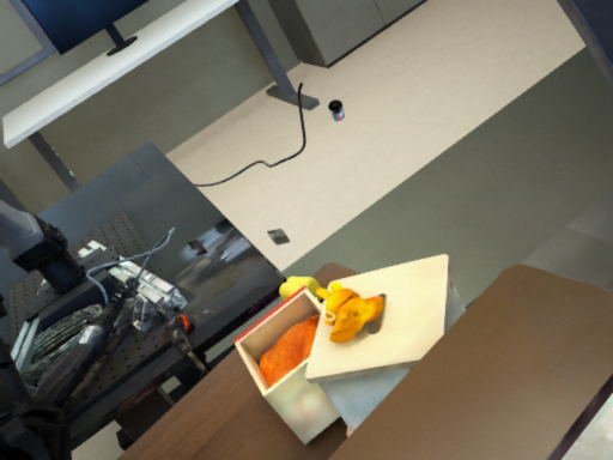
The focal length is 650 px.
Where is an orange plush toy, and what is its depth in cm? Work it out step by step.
Pixel: (345, 313)
Edge pixels: (323, 317), (383, 298)
Size in the image = √((383 − 323)² + (317 − 298)²) = 63 px
True size ≈ 6.7 cm
Depth = focal length × true size ÷ size in the image = 650 × 6.7 ÷ 63 = 69.1 cm
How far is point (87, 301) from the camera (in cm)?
116.6
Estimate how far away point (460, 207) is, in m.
2.229
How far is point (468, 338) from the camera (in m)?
0.585
